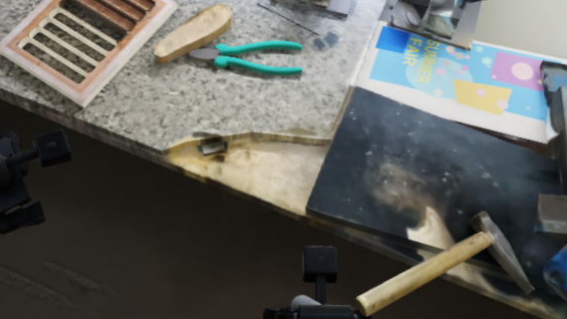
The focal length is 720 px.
From the hammer located at x=497, y=243, how far is the tan wooden block located at x=185, y=42? (Unit: meters) Leave out the unit.
0.557

What's the distance to the green handled pliers located at x=221, y=51 from the camera position? (Unit: meters) Leave out the unit.
1.137

How far is point x=85, y=57 from me, looking through this camera? (Unit: meters) Leave out the unit.
1.123

Estimate depth: point x=296, y=73. (Unit: meters) Leave out the unit.
1.133

Say the depth of the tan wooden block located at x=185, y=42. (Unit: meters) Leave out the unit.
1.128

Find the distance between point x=415, y=284 and the camera. (Unit: meters) Leave out the unit.
0.923

How far back from the lens is the hammer located at x=497, y=243? (Unit: meters) Leave out the unit.
0.989

